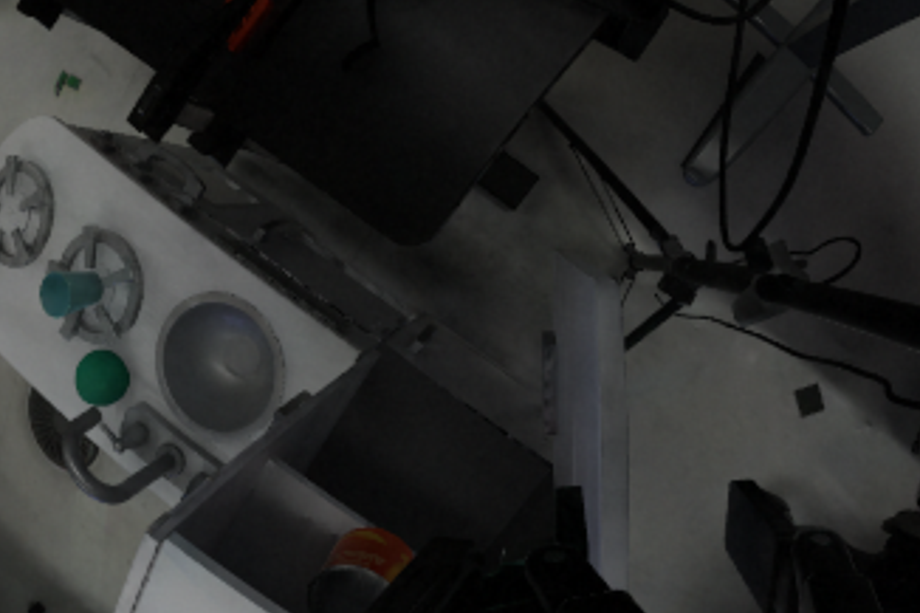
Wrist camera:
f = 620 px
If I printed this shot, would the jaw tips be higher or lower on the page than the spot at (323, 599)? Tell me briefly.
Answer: In the shot, the jaw tips appear higher than the spot at (323, 599).
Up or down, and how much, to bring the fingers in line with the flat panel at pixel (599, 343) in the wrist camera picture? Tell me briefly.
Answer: About 0.040m up.
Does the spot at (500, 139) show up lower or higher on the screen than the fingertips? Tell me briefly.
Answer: In the 2D image, the spot at (500, 139) appears higher than the fingertips.
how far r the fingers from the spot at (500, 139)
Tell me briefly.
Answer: Around 0.241m, I'd say.
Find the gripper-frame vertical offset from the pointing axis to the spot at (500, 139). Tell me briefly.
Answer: Go 0.131m up.
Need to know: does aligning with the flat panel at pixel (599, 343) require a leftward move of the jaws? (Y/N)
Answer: Y
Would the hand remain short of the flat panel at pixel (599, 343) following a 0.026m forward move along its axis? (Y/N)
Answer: Y
